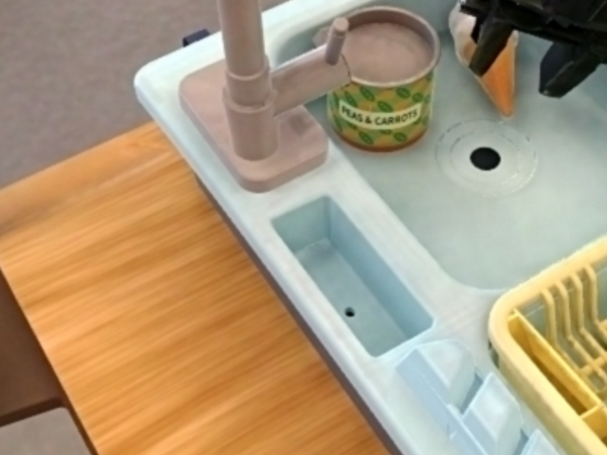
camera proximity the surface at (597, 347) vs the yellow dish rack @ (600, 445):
yellow dish rack @ (600, 445)
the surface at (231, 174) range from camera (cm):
53.9
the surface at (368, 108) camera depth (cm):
58.7
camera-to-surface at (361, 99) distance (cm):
58.3
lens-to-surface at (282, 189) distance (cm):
53.4
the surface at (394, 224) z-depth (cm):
51.8
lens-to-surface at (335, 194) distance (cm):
53.1
